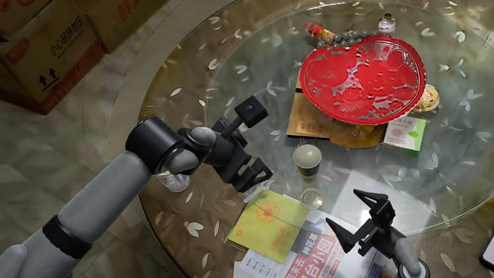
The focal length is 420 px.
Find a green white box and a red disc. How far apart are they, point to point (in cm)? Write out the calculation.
Green white box: at (399, 132), depth ≈ 105.1 cm
Red disc: at (395, 68), depth ≈ 109.1 cm
Difference in the image plane ≈ 16.9 cm
Depth difference = 109.1 - 105.1 = 4.0 cm
Distance = √(difference in the image plane² + depth difference²) = √(16.9² + 4.0²) = 17.4 cm
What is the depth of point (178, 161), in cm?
56.2
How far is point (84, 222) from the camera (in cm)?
52.2
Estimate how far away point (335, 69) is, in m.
1.129
